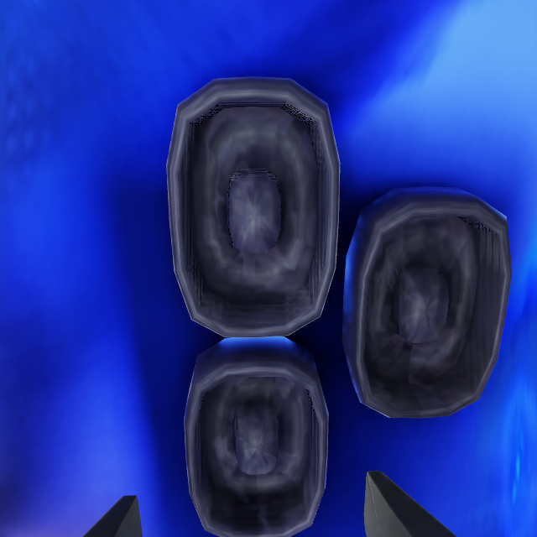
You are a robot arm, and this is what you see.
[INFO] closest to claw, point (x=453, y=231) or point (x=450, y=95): Point (x=453, y=231).
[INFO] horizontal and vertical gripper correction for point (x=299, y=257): 1.0 centimetres to the right / 5.1 centimetres up.
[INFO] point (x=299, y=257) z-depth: 10.2 centimetres.
